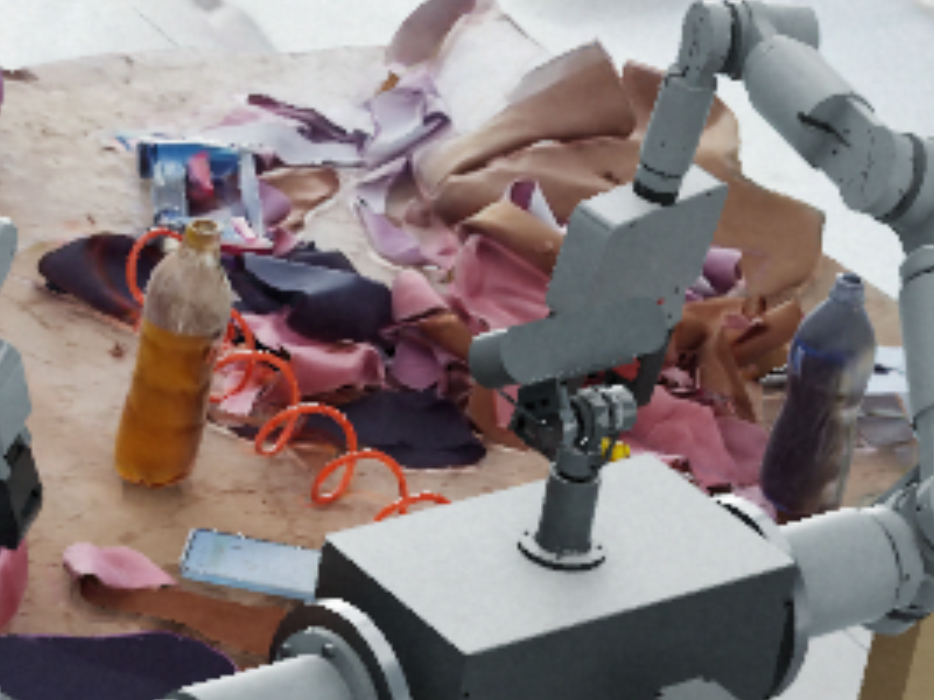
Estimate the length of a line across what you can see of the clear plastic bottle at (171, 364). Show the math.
True size ~ 7.1 cm
Endpoints: (136, 357), (212, 373)
Size in the image = sqrt((212 - 136)**2 + (373 - 357)**2) = 78 px
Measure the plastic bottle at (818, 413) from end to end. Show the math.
True size ~ 24.2 cm
Endpoints: (793, 513), (855, 273)
Size in the image = sqrt((855 - 793)**2 + (513 - 273)**2) = 248 px
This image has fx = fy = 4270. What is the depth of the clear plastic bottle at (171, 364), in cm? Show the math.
Depth = focal length * true size / size in the image = 4270 * 7.1 / 78 = 388.7 cm
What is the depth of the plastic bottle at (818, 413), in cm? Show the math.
Depth = focal length * true size / size in the image = 4270 * 24.2 / 248 = 416.7 cm
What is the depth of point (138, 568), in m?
3.861
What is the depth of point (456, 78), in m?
4.674
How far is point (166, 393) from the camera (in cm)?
391.8
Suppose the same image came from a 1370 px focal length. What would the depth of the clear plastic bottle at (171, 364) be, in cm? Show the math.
Depth = focal length * true size / size in the image = 1370 * 7.1 / 78 = 124.7 cm
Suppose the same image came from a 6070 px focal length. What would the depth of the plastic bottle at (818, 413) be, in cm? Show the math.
Depth = focal length * true size / size in the image = 6070 * 24.2 / 248 = 592.3 cm
